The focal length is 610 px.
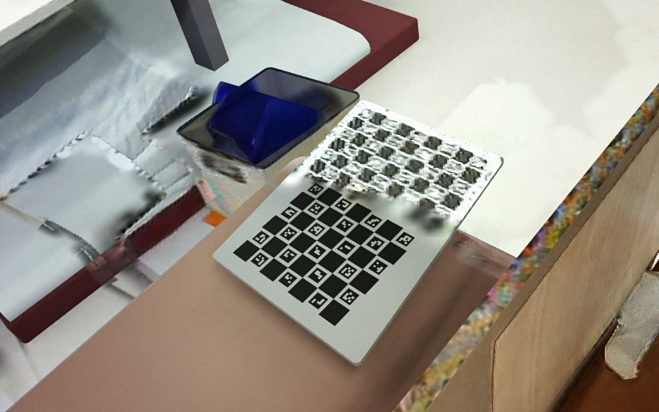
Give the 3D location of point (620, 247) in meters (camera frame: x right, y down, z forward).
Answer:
(0.165, 0.024, 0.345)

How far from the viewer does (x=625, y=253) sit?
36.3 centimetres

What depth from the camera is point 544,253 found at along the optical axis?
0.236 m

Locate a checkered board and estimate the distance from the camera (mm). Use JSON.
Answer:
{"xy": [393, 226], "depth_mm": 589}

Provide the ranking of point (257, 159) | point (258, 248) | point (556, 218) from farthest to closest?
point (257, 159) > point (258, 248) > point (556, 218)

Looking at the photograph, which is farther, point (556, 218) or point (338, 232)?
point (338, 232)

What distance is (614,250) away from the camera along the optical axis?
13.23 inches

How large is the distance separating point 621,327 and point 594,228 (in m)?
0.143

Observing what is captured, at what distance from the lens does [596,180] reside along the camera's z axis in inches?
10.10

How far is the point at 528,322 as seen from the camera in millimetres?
257

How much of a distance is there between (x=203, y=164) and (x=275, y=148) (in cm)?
22.4

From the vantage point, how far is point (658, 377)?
0.362 metres

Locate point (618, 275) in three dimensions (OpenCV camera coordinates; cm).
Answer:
(17.7, 4.3, 37.2)

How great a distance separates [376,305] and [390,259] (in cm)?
5.1

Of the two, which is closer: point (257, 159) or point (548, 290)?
point (548, 290)

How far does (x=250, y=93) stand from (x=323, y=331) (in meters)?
1.127

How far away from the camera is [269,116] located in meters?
1.473

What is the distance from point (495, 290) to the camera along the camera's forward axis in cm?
22.9
